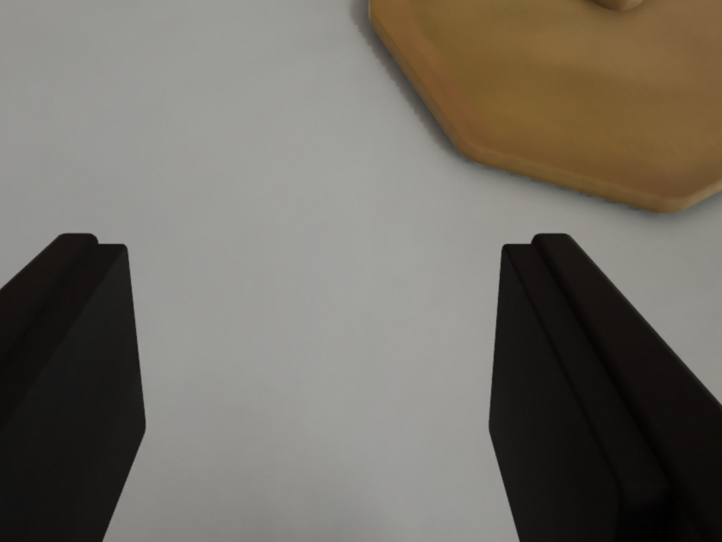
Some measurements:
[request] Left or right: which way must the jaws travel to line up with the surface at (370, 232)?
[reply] Right!
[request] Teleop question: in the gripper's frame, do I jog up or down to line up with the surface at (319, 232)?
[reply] Down.
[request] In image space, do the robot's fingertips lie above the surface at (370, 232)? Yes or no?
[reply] No.
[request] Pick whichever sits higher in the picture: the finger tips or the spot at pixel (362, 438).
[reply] The finger tips.
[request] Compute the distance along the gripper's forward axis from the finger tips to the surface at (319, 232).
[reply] Approx. 16.3 cm.
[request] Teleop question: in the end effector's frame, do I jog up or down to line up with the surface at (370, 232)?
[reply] Down.
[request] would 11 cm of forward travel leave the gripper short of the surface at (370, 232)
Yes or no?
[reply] yes
